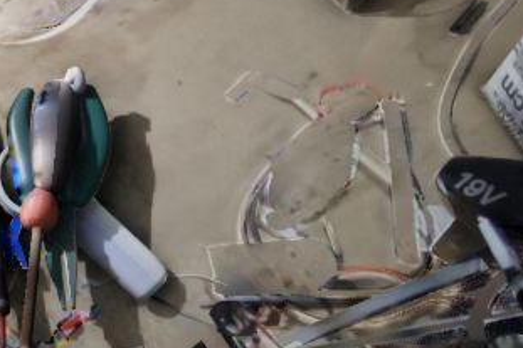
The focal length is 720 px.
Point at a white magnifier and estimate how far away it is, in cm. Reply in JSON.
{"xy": [110, 239], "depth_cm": 46.2}
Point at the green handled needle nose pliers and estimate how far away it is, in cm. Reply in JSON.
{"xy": [98, 131], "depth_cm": 47.1}
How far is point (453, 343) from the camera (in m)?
0.46
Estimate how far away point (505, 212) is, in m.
0.46
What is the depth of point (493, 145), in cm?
50.8
